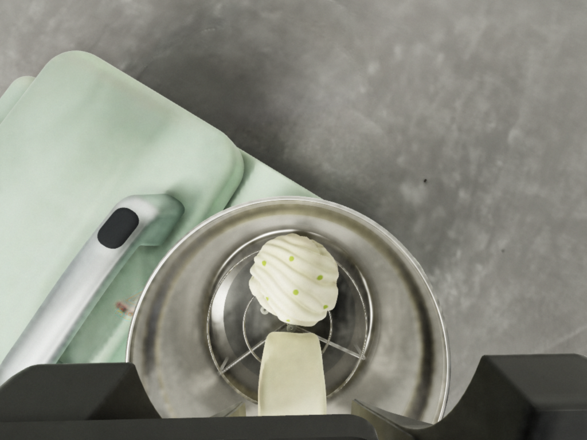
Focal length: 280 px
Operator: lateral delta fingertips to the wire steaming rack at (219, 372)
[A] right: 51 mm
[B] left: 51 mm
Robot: [B] left: 51 mm
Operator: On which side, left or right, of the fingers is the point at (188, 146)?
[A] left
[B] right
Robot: [A] left
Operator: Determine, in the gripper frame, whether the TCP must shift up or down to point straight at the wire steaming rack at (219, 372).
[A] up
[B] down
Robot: [B] down
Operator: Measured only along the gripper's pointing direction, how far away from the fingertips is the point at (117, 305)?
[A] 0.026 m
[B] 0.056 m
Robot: [B] 0.056 m
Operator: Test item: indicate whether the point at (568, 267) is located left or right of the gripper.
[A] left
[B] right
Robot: [B] right
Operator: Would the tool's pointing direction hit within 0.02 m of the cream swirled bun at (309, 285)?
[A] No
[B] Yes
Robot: [A] No
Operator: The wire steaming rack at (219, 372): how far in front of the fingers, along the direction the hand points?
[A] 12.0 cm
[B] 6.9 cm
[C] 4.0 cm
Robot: [C] 4.0 cm
